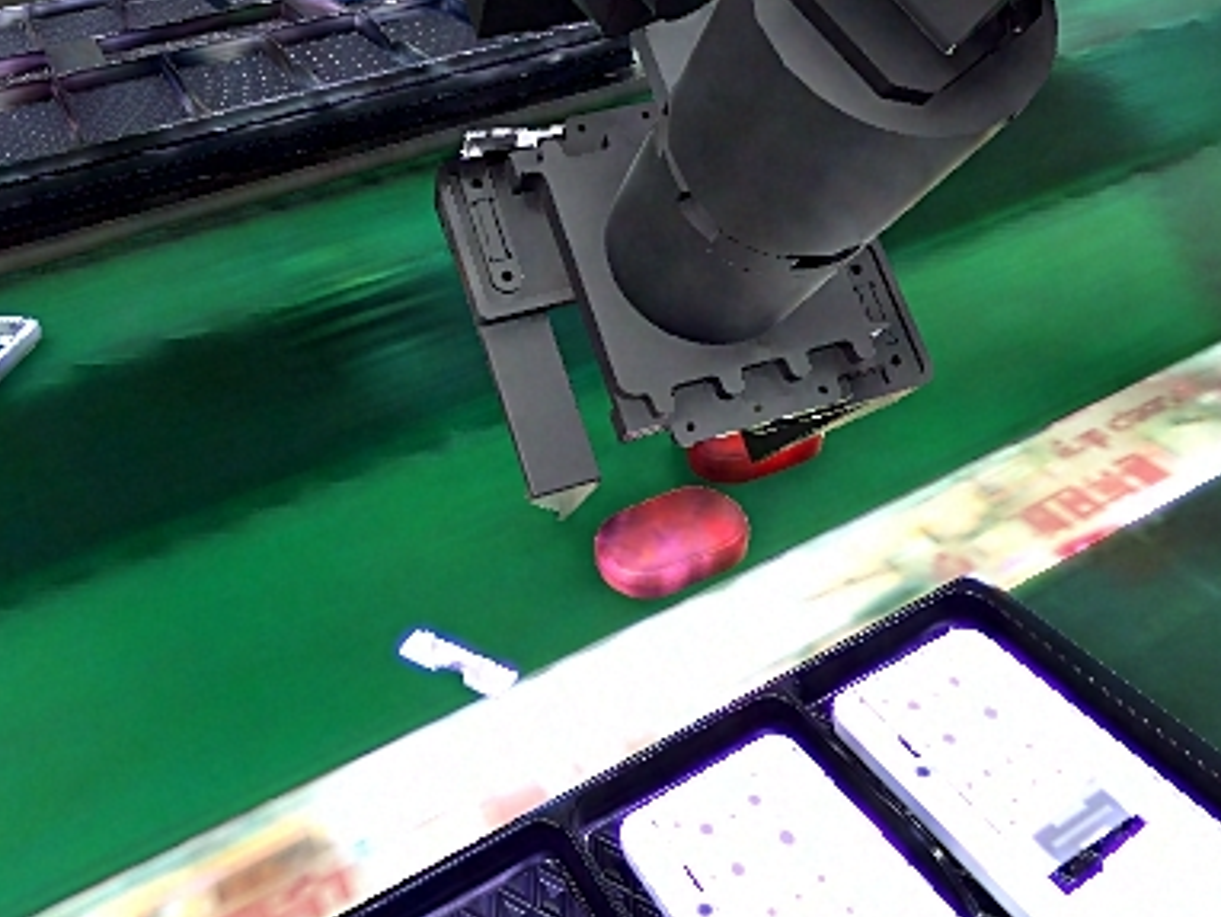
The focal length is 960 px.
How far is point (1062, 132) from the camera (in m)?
0.622
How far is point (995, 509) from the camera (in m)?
0.365
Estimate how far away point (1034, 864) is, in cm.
24.6
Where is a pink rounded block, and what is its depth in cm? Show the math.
Pixel: (692, 551)
Endpoints: (601, 569), (744, 514)
Apparent span = √((744 − 601)² + (569 − 514)²) = 153 px
True span ≈ 5.8 cm
Distance = focal length × true span ÷ apparent span = 960 × 5.8 ÷ 153 = 36.4 cm
